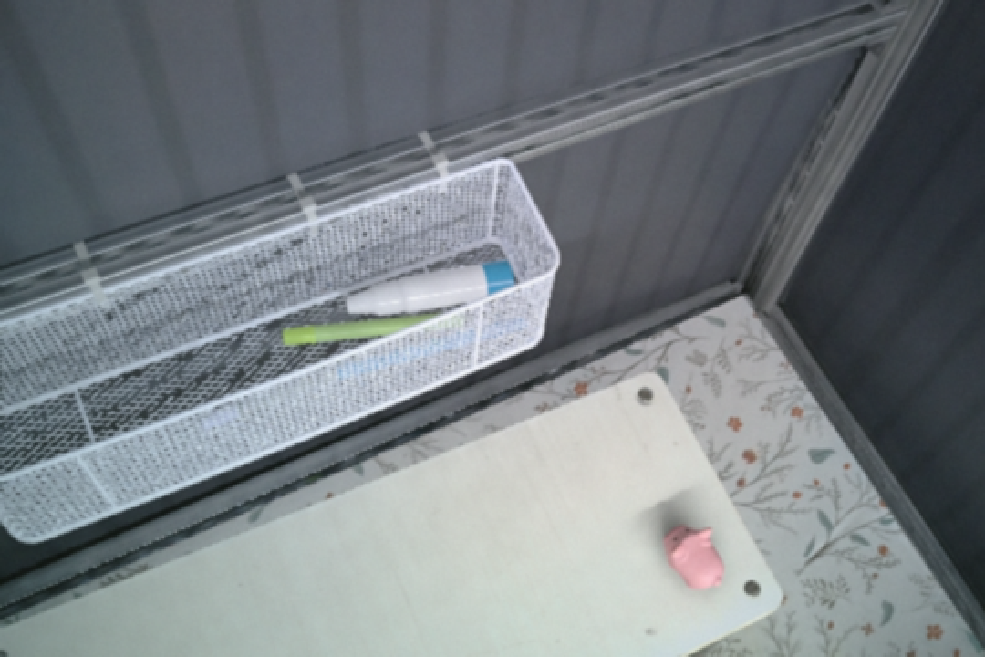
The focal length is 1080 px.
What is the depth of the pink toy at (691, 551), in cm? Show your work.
Actual span ~ 4.5 cm
Edges: (683, 525), (704, 589)
Apparent span = sqrt((704 - 683)**2 + (589 - 525)**2) = 67 px
Distance = focal length * actual span / apparent span = 1080 * 4.5 / 67 = 72.5 cm
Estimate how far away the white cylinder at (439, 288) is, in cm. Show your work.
Actual span ~ 12.4 cm
Edges: (346, 305), (513, 275)
Apparent span = sqrt((513 - 346)**2 + (305 - 275)**2) = 170 px
Distance = focal length * actual span / apparent span = 1080 * 12.4 / 170 = 78.8 cm
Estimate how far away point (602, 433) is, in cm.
79.0
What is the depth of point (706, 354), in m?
1.230
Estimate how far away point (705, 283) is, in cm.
129.5
